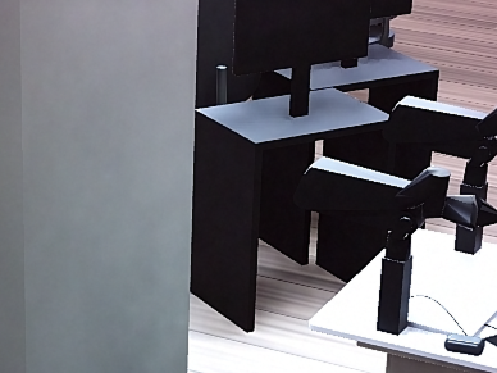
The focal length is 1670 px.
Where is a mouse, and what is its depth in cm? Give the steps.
Position in the image: (460, 341)
Endpoints: (444, 341), (485, 348)
Span in the image = √((485 − 444)² + (348 − 341)²) = 42 px
True span ≈ 10.0 cm
Depth = focal length × true span ÷ span in the image = 1670 × 10.0 ÷ 42 = 397.6 cm
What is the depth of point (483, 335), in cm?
421.9
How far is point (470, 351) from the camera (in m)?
4.09
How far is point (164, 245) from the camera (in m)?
3.19
